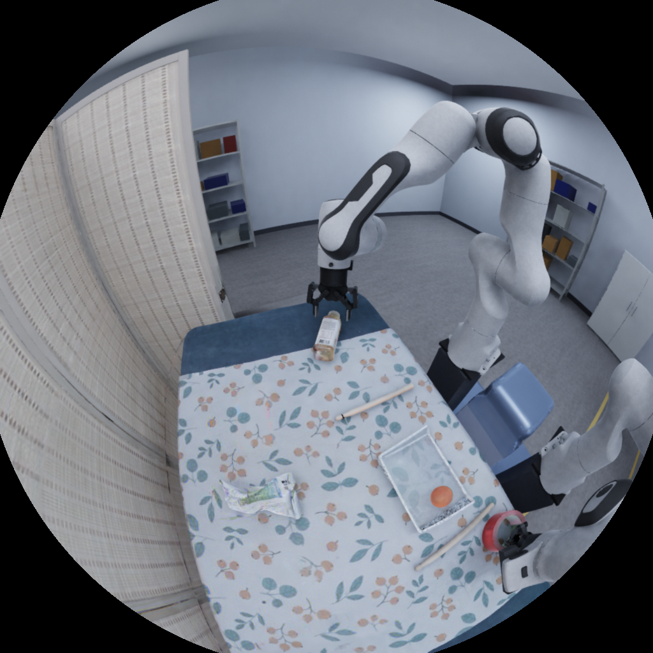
- Please report the distance between the lens and the drink bottle at pixel column 326, row 333.
a: 16.6 inches b: 27.5 inches c: 10.0 inches d: 6.1 inches
- b
- The wooden stick at pixel column 363, row 407 nearer to the lens than the white wire mesh tray at pixel column 410, row 459?
a: Yes b: No
- b
- Distance of the red tape roll at pixel column 490, row 535 from the lens?
a: 22.5 inches b: 10.7 inches
- b
- For pixel column 413, row 560 and pixel column 220, row 469, which is farther from the camera?
a: pixel column 220, row 469 b: pixel column 413, row 560
- a
- How far into the scene is pixel column 300, row 386, counting from the camera?
a: 41.9 inches b: 24.9 inches c: 70.4 inches d: 14.8 inches
- b
- Please tell me the depth of pixel column 412, row 564 as seen from the camera.
a: 11.2 inches b: 5.4 inches c: 2.6 inches d: 23.0 inches
- a
- distance from camera to pixel column 249, row 535?
a: 29.3 inches b: 19.8 inches c: 13.4 inches
- c
